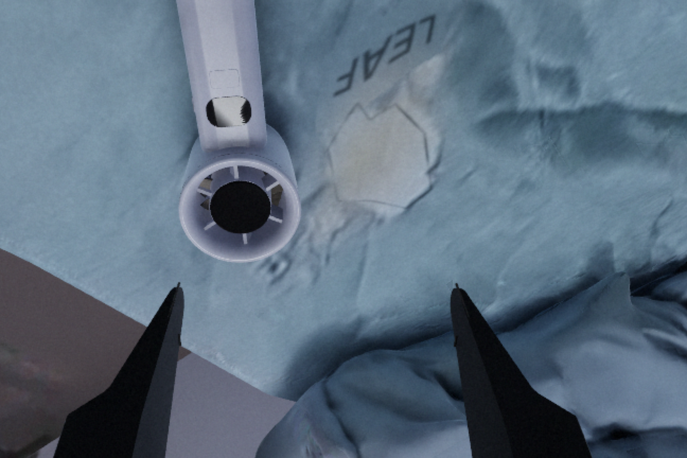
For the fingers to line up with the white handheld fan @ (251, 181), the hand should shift 2.5 centimetres left.
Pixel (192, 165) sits 13.3 centimetres from the gripper's fingertips.
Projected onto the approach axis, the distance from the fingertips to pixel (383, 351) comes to 14.9 centimetres.
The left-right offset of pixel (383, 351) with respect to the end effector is 6.4 centimetres right.
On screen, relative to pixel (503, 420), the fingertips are higher.
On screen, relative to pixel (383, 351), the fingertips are higher.
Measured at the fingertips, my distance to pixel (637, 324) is 33.5 centimetres.
